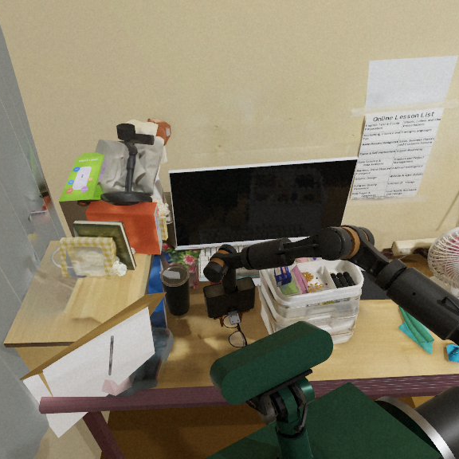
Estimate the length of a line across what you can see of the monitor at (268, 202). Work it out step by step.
Actual span ≈ 52.7 cm
Endpoints: (172, 210), (348, 197)
Apparent span = sqrt((348 - 172)^2 + (210 - 197)^2) = 176 px
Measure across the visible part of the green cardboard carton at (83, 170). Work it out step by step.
Actual span ≈ 14.0 cm
Endpoints: (76, 199), (89, 152)
Apparent span = sqrt((89 - 76)^2 + (199 - 152)^2) = 49 px
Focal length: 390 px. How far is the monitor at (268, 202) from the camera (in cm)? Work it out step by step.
Depth = focal length * actual span / apparent span = 390 * 52.7 / 176 = 116.8 cm
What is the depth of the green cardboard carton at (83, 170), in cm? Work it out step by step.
Depth = focal length * actual span / apparent span = 390 * 14.0 / 49 = 111.4 cm
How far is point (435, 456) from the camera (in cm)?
49.8
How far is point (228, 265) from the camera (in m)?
0.952
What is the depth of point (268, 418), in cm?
47.5
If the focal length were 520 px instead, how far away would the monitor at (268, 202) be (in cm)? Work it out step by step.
Depth = focal length * actual span / apparent span = 520 * 52.7 / 176 = 155.7 cm
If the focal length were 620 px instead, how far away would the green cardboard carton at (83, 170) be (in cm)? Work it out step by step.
Depth = focal length * actual span / apparent span = 620 * 14.0 / 49 = 177.1 cm
